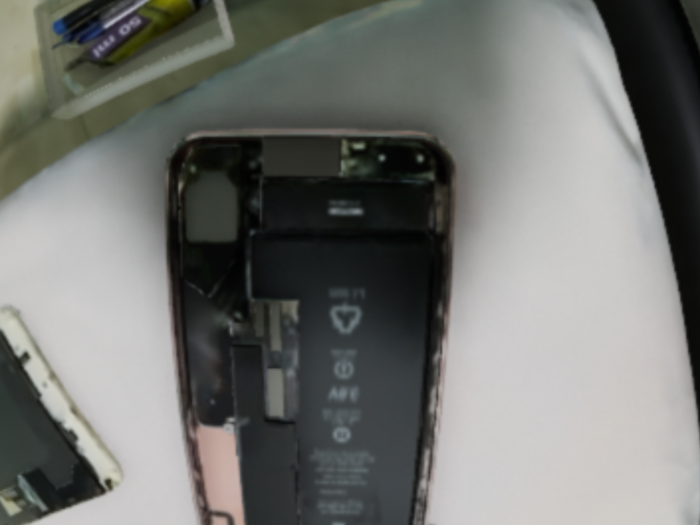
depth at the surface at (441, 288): 0.125 m.
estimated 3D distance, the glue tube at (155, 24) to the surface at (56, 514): 0.351 m.
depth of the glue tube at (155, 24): 0.325 m.
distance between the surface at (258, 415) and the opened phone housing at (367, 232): 0.061 m.
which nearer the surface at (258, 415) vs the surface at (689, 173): The surface at (258, 415).
